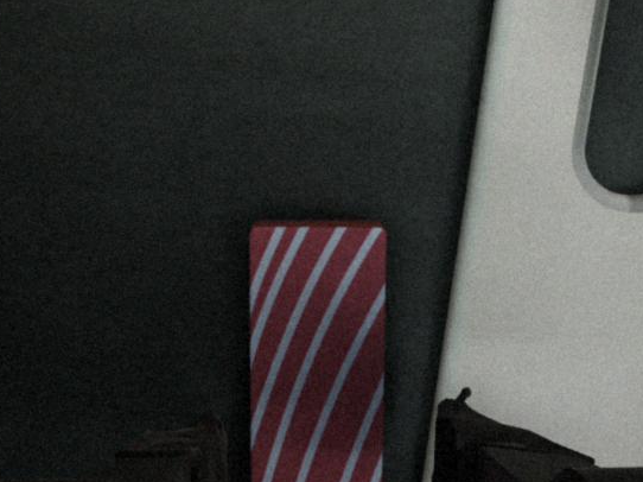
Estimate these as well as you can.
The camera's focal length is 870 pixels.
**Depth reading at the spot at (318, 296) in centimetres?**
16.9

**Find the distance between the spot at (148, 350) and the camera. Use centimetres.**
18.2

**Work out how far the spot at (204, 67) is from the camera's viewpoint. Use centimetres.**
17.3

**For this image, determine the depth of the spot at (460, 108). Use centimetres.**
17.5

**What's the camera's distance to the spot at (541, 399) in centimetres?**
17.8

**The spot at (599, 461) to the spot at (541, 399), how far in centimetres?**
1.8

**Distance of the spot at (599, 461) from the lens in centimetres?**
18.0

